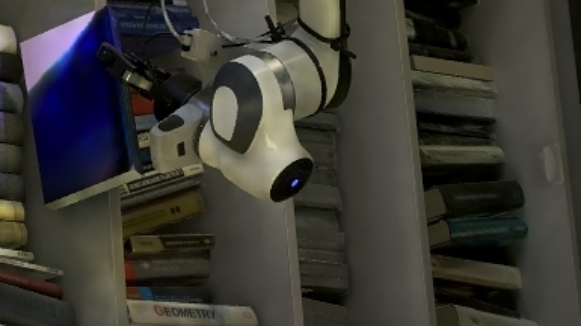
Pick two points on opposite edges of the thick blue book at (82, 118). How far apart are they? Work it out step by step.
Real span: about 23.1 cm
Opposite edges: (66, 22), (95, 194)
Span in pixels = sqrt((95 - 66)^2 + (194 - 22)^2) = 174 px
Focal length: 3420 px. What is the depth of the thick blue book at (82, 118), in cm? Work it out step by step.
Distance = focal length * real span / span in pixels = 3420 * 23.1 / 174 = 454.0 cm
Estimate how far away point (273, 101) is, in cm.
409.4
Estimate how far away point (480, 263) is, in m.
5.169
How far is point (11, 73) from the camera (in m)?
4.469
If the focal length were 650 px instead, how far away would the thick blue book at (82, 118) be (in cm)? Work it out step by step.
Distance = focal length * real span / span in pixels = 650 * 23.1 / 174 = 86.3 cm
